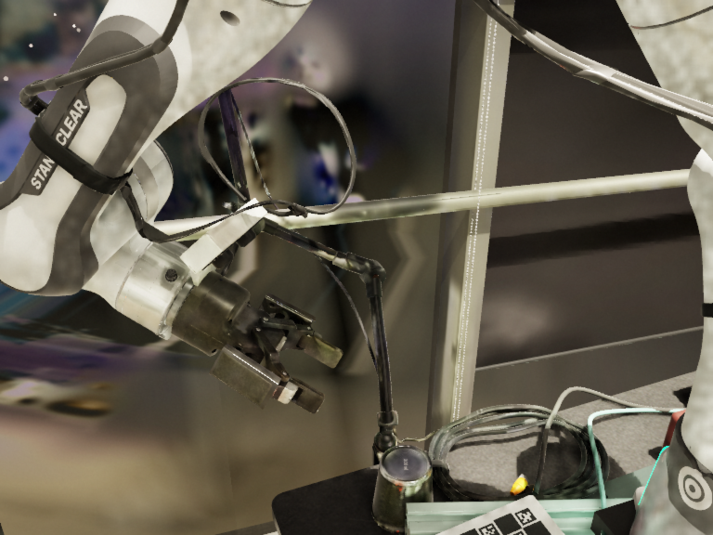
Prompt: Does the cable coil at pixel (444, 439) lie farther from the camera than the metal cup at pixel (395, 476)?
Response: Yep.

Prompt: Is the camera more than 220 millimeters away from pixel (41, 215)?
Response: Yep.

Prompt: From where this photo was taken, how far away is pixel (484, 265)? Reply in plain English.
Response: About 1307 millimeters.

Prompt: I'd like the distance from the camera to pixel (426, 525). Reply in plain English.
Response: Depth: 619 millimeters.

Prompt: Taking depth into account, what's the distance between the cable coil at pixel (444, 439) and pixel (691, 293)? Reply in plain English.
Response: Just about 1184 millimeters.

